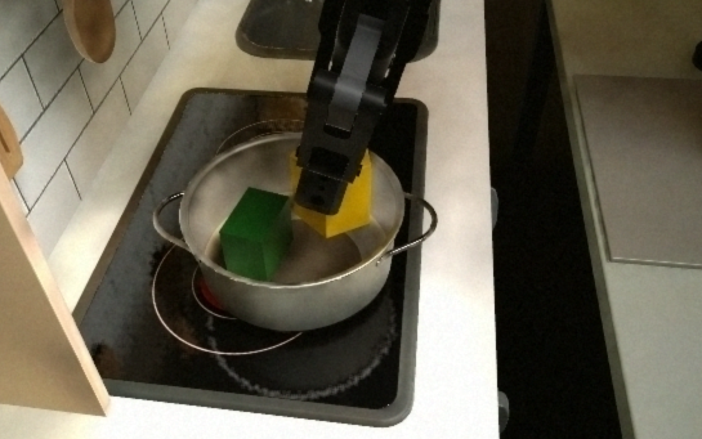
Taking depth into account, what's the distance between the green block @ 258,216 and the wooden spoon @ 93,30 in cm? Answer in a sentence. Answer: That's roughly 15 cm.
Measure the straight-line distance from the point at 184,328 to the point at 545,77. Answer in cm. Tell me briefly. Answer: Roughly 97 cm in a straight line.
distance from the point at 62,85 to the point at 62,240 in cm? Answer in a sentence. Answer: I'd say 10 cm.
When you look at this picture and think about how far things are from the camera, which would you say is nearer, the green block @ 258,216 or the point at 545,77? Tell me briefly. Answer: Looks like the green block @ 258,216.
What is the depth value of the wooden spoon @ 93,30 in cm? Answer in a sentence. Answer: I'd estimate 39 cm.
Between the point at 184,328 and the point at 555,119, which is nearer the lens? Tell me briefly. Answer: the point at 184,328
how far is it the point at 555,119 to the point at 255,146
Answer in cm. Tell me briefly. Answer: About 116 cm apart.
